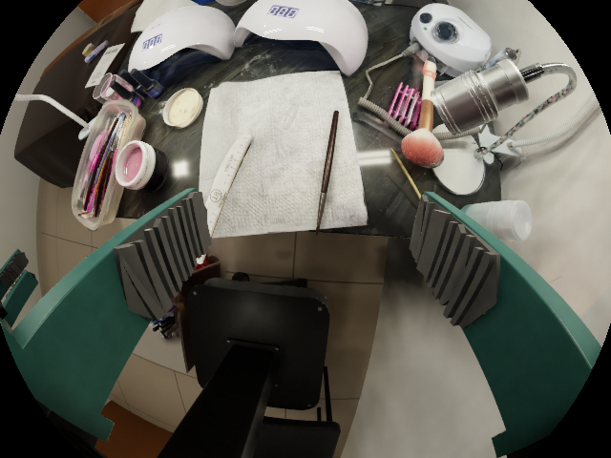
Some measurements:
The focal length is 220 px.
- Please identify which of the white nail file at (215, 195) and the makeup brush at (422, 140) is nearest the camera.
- the makeup brush
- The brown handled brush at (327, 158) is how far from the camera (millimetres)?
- 242 millimetres
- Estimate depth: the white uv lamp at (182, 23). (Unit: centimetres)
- 17.4 centimetres
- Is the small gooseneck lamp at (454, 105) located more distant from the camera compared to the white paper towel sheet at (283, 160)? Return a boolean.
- false
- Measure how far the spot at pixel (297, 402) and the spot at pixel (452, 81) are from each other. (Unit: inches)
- 35.4 inches
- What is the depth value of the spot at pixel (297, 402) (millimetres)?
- 624 millimetres
